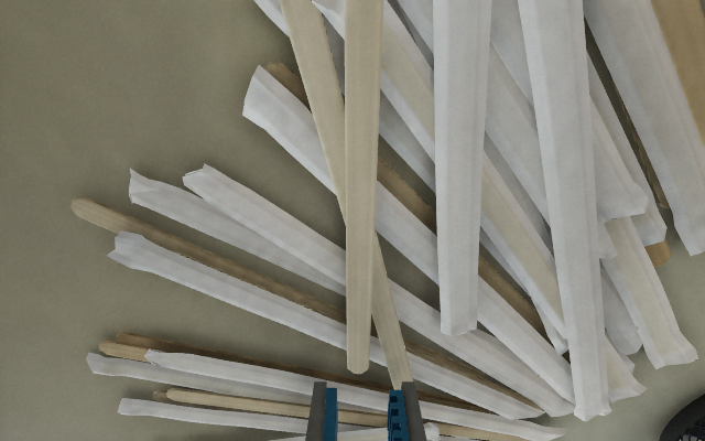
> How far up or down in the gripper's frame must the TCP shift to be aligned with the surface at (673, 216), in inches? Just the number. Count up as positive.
2.3
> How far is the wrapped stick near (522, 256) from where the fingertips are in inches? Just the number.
2.5
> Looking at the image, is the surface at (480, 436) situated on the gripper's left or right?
right
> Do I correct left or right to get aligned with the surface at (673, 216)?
right
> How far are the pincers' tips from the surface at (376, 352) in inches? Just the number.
0.6
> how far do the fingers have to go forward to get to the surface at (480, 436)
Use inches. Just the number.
0.7
